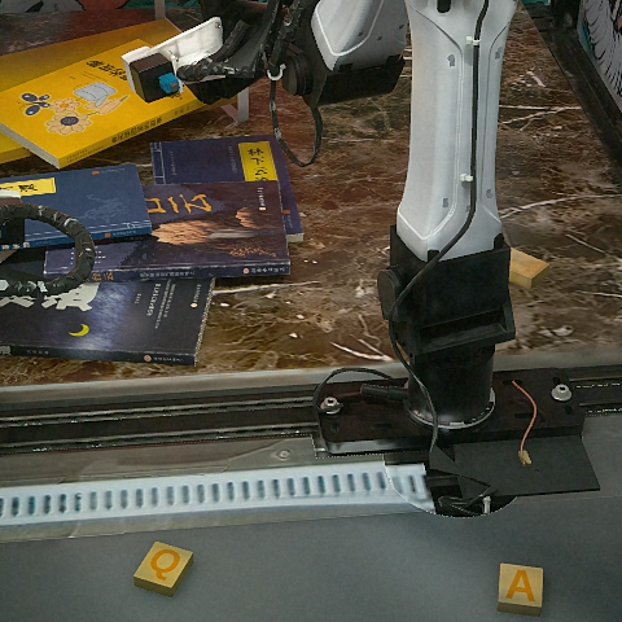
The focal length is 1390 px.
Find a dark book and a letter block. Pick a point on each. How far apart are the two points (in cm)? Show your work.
Dark book: at (132, 325), depth ≈ 115.0 cm
Letter block: at (513, 585), depth ≈ 92.2 cm
Gap in the image plane ≈ 32.7 cm
Depth gap = 115.0 − 92.2 = 22.8 cm
Total distance = √(gap in the image plane² + depth gap²) = √(32.7² + 22.8²) = 39.9 cm
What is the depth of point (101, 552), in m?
0.959
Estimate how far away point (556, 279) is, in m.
1.226
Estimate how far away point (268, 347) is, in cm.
114.7
